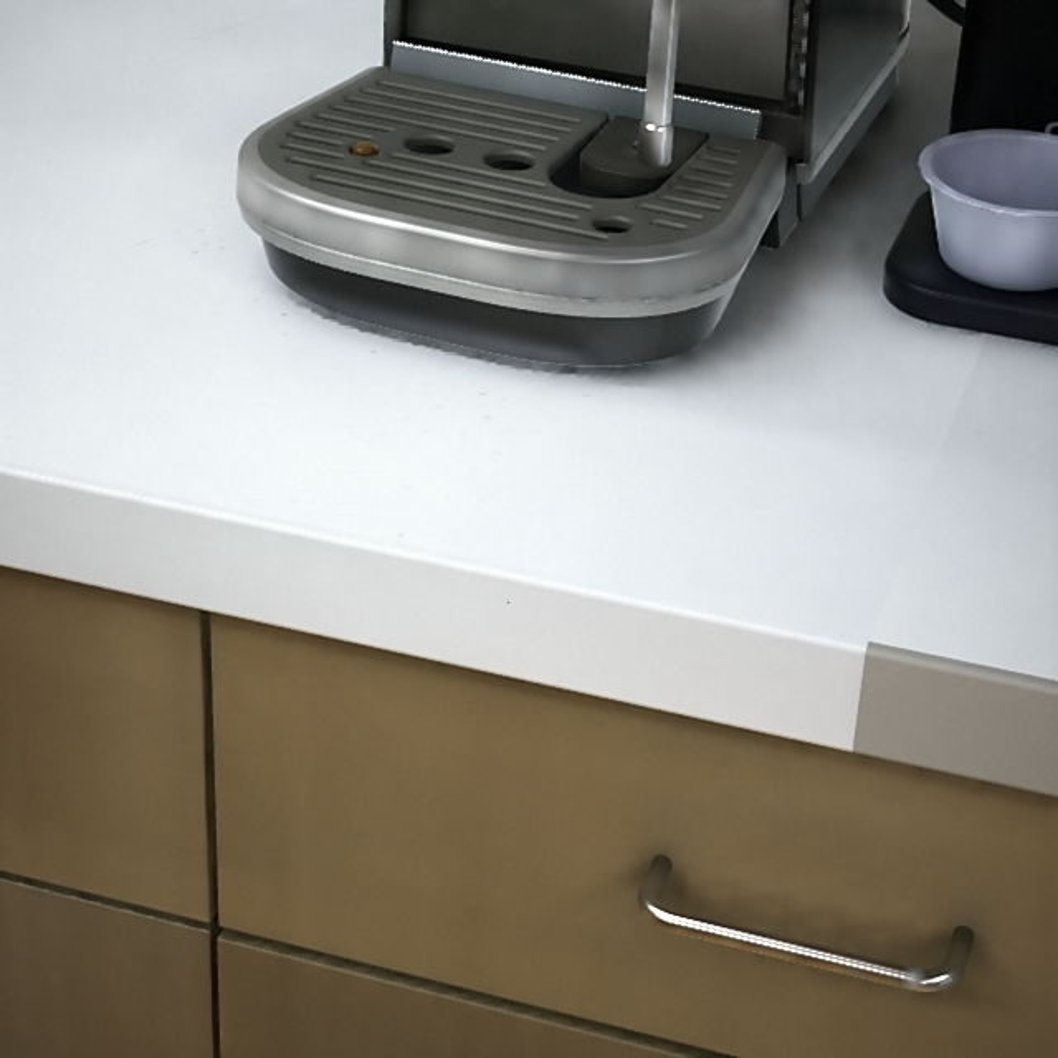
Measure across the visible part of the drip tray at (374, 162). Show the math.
Actual span: about 18.7 cm
Edge pixels: (238, 157), (752, 255)
Apparent span = sqrt((752 - 238)^2 + (255 - 157)^2) = 523 px
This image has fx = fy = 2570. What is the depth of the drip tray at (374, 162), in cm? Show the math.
Depth = focal length * actual span / apparent span = 2570 * 18.7 / 523 = 91.9 cm
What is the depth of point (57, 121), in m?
1.066
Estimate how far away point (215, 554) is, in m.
0.815
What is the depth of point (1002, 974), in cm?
83.8
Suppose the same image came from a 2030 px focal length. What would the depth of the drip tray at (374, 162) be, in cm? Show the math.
Depth = focal length * actual span / apparent span = 2030 * 18.7 / 523 = 72.6 cm
